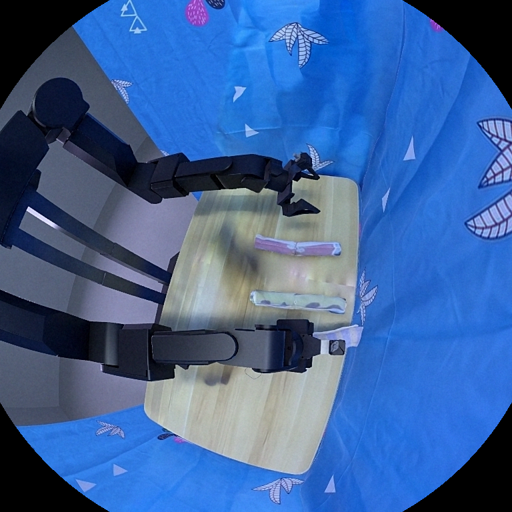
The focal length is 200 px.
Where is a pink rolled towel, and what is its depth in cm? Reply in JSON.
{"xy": [302, 251], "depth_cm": 57.0}
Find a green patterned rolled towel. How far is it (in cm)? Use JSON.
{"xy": [327, 304], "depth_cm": 49.4}
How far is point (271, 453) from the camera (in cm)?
39.2
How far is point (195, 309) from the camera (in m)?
0.607
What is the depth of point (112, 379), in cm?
130.5
